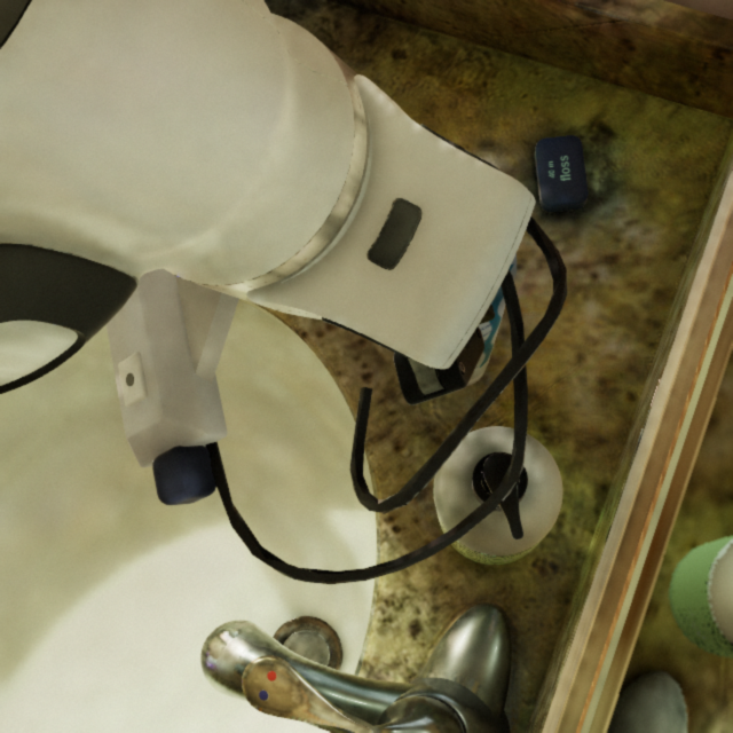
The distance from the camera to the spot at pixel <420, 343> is 31.2 cm.
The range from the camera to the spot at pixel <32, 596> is 76.3 cm.
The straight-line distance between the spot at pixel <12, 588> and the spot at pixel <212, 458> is 45.1 cm.
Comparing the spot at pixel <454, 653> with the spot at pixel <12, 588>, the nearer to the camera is the spot at pixel <454, 653>.
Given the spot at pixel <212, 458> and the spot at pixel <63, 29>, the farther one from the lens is the spot at pixel <212, 458>.
